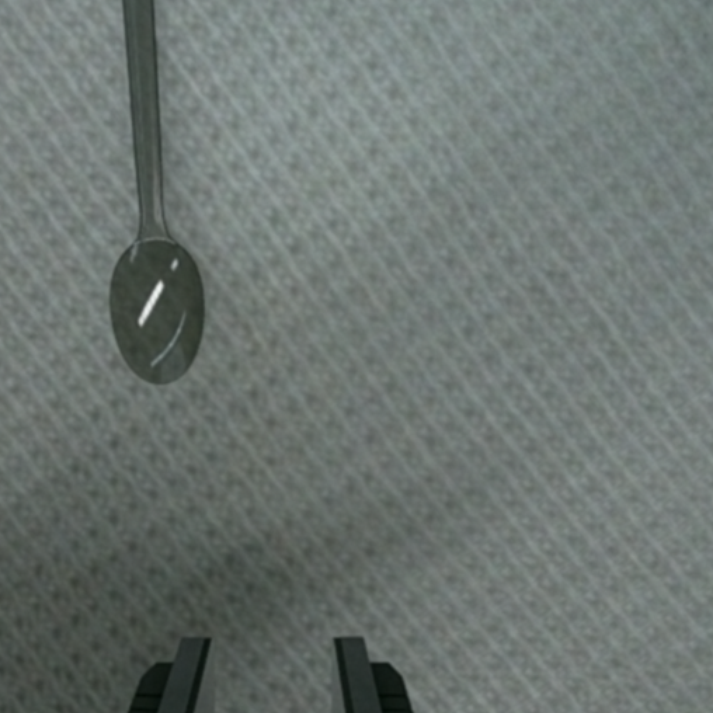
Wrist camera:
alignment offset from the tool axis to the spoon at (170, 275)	left 3 cm, up 9 cm
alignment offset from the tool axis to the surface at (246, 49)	left 1 cm, up 16 cm
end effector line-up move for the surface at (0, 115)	left 9 cm, up 14 cm
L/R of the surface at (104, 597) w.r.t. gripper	left
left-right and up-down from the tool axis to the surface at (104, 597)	left 6 cm, down 2 cm
